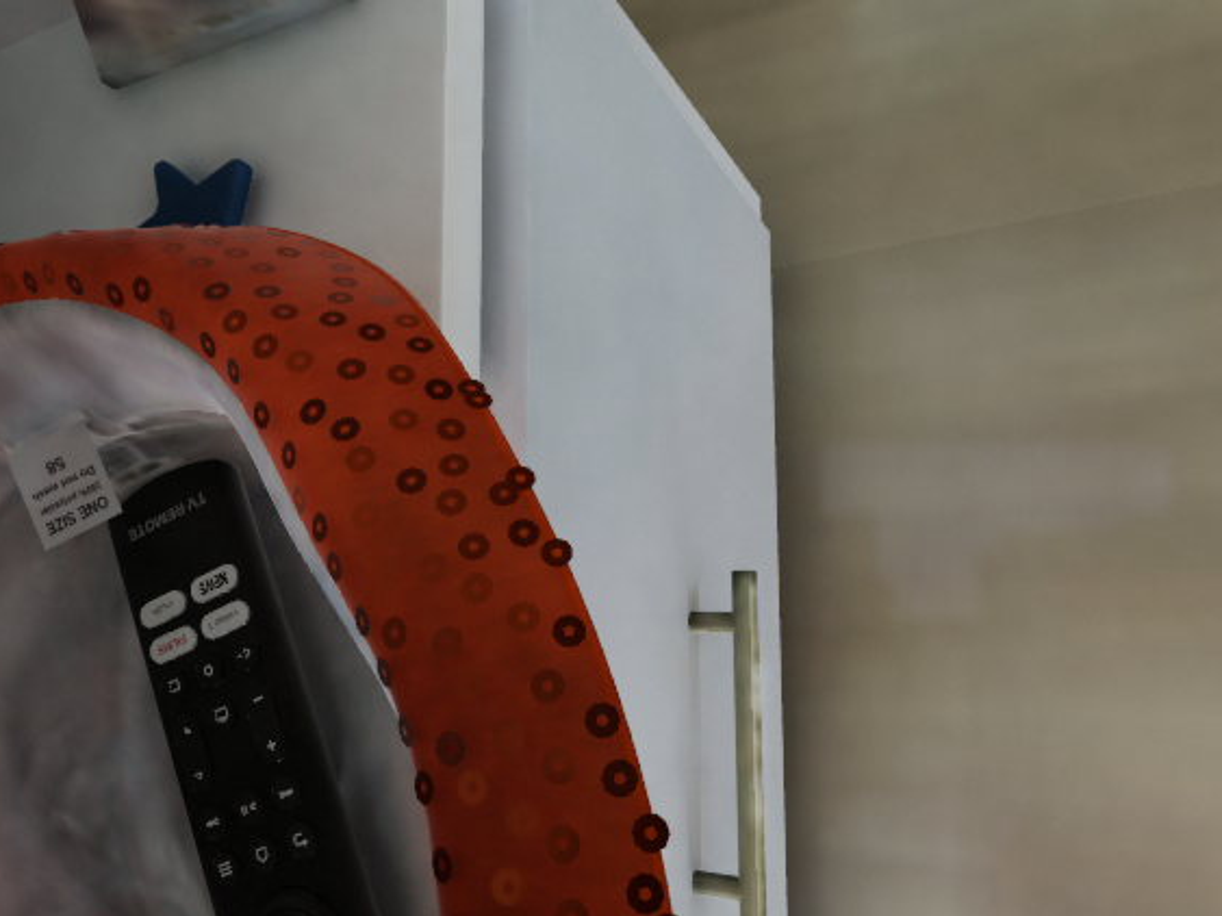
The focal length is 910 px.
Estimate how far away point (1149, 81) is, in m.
0.525
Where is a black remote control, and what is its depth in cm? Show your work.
Pixel: (213, 589)
Edges: (165, 738), (310, 692)
Apparent size = √((310 - 165)² + (738 - 692)²) = 152 px
True size ≈ 3.8 cm
Depth = focal length × true size / apparent size = 910 × 3.8 / 152 = 22.8 cm
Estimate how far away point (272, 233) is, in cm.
18.1
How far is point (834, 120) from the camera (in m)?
0.606
